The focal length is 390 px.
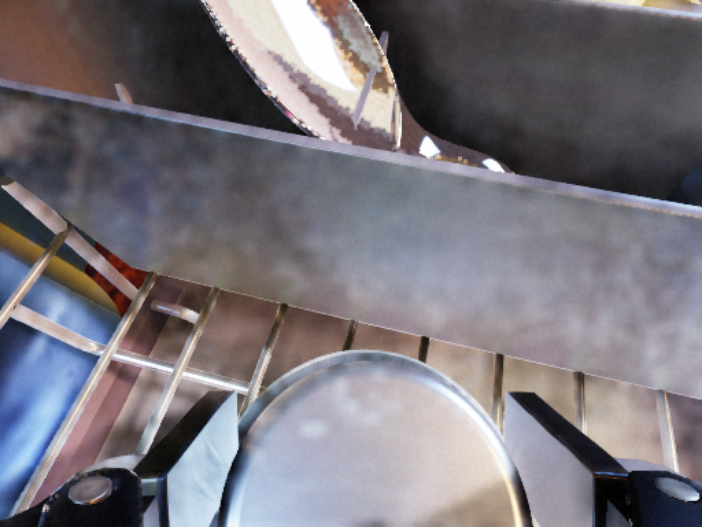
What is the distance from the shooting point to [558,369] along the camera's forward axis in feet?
0.64

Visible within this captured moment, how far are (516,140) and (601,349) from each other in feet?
0.23

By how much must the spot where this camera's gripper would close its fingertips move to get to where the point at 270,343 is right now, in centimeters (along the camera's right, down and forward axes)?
(-3.7, -1.0, 4.9)

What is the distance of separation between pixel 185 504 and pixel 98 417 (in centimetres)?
13.6

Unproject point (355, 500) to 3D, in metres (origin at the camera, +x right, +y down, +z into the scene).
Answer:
(0.001, 0.043, 0.072)

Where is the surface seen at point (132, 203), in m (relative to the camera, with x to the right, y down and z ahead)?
(-0.062, -0.017, 0.111)

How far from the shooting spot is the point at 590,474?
6.5 centimetres

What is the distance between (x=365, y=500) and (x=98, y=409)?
6.18 inches

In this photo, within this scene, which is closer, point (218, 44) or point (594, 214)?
point (594, 214)

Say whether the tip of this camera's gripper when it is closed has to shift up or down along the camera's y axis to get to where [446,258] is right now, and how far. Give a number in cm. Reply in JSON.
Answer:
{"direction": "up", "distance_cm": 4.3}

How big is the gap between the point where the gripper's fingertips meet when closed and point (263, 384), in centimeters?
9.6

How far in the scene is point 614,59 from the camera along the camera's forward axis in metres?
0.10

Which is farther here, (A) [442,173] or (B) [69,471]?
(B) [69,471]

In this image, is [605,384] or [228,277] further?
[605,384]

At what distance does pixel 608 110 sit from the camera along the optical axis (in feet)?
0.36

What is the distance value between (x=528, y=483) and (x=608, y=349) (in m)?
0.06

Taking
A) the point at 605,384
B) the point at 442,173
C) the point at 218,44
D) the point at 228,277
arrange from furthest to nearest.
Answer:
the point at 605,384 > the point at 228,277 > the point at 218,44 > the point at 442,173

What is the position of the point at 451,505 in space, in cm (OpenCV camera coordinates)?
(1.8, 4.4, 7.2)

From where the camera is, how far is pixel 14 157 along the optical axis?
10.3cm

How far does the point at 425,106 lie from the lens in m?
0.12

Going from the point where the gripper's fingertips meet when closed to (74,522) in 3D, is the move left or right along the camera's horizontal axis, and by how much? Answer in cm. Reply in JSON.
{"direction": "left", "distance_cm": 4.0}

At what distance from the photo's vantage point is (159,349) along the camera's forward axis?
19.9 centimetres

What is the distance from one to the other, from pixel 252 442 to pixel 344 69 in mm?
85

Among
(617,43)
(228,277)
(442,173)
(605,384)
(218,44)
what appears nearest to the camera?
(442,173)

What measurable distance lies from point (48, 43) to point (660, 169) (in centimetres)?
18.4

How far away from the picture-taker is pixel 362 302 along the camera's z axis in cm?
13.9

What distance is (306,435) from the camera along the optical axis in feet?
0.26
